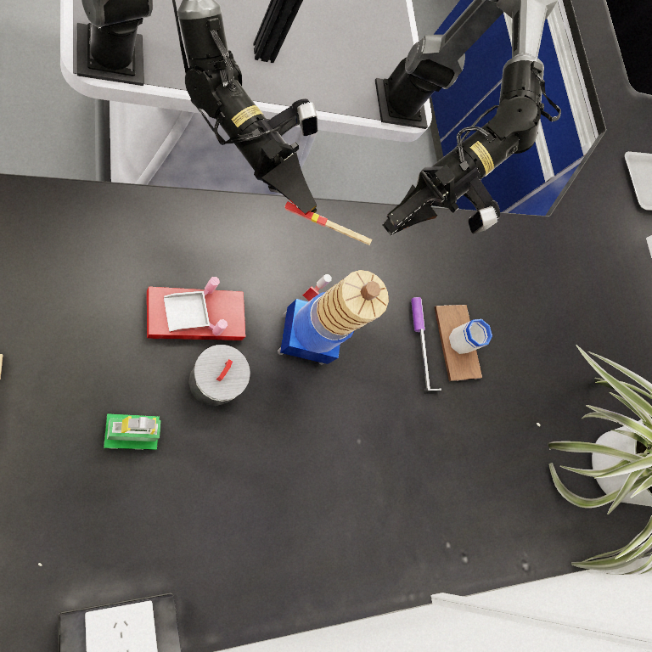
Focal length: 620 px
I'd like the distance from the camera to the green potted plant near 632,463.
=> approx. 0.962 m
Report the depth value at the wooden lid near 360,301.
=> approx. 0.853 m
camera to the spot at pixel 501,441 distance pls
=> approx. 1.188 m
